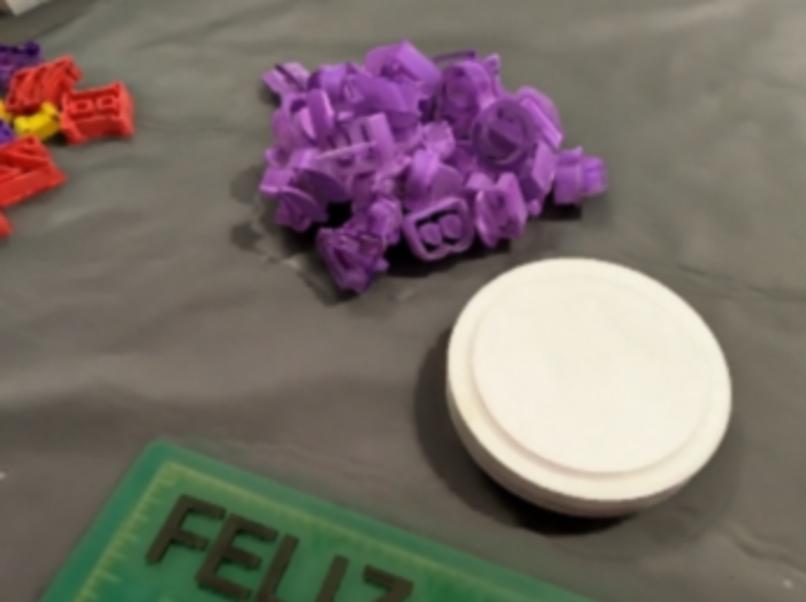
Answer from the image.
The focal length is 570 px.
Operator: Jaw opening for the white round lid? A rough figure will do. Spell it out.
Robot: ten centimetres
Operator: Please report the distance between the lens and the white round lid. A rough figure will do. Spell it out.
Robot: nineteen centimetres
